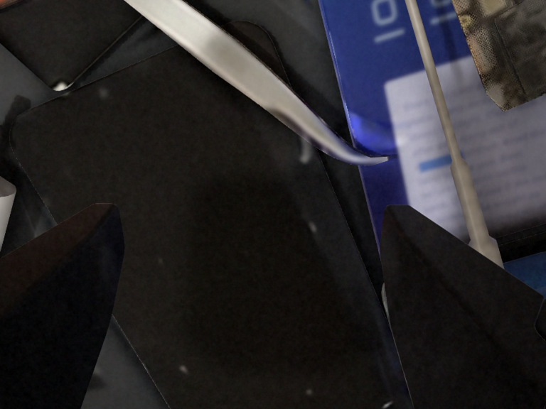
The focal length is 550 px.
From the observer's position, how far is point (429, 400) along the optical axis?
3.05 inches

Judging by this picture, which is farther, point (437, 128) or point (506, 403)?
point (437, 128)

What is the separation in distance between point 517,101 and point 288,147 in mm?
67

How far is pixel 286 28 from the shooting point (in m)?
0.162

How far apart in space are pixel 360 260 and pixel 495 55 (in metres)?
0.074

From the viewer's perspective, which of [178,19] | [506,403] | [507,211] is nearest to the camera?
[506,403]

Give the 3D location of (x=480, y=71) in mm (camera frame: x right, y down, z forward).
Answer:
(58, -37, 155)

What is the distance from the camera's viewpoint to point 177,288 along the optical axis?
0.185m

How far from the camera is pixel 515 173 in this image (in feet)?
0.546

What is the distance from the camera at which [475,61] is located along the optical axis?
0.154 metres

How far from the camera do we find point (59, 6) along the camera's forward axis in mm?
156

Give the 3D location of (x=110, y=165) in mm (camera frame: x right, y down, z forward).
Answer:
(-50, -12, 171)

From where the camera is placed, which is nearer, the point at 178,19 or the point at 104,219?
the point at 104,219

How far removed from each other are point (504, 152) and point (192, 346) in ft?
0.392

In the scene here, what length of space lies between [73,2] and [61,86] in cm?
2.4

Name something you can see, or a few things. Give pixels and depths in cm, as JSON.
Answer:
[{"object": "steel tweezers", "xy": [192, 34], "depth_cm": 14.8}]

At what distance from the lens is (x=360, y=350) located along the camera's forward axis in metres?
0.192

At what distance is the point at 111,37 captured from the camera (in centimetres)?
15.9
